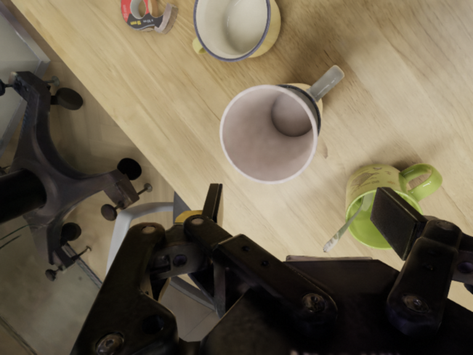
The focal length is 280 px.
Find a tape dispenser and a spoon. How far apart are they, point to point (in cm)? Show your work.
Tape dispenser: pixel (149, 16), depth ≈ 42.7 cm
Spoon: pixel (334, 240), depth ≈ 32.0 cm
Gap in the image plane ≈ 40.2 cm
Depth gap = 42.7 − 32.0 = 10.7 cm
Straight-line distance = √(gap in the image plane² + depth gap²) = √(40.2² + 10.7²) = 41.6 cm
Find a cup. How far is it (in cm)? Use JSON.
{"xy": [321, 90], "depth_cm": 30.3}
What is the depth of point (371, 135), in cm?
39.7
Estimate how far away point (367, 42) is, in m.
0.358
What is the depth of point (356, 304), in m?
0.078
